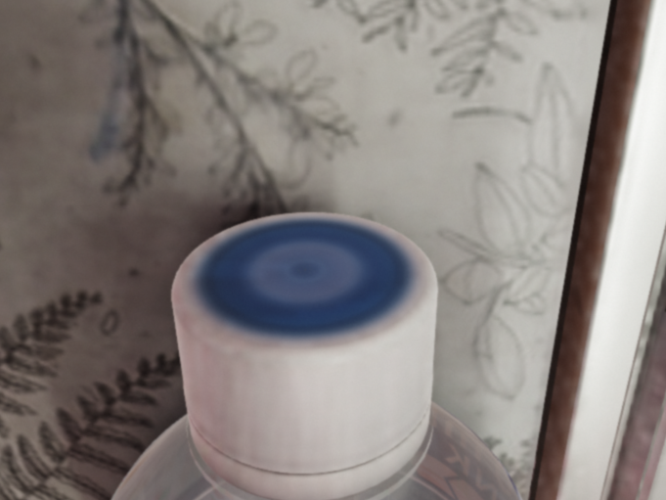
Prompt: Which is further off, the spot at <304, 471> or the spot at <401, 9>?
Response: spot at <401, 9>

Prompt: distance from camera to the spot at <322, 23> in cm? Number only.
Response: 9.1

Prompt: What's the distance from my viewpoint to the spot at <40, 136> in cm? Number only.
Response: 9.8

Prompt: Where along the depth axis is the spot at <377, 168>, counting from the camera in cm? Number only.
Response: 10.3

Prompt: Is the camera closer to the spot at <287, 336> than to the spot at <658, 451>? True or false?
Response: True

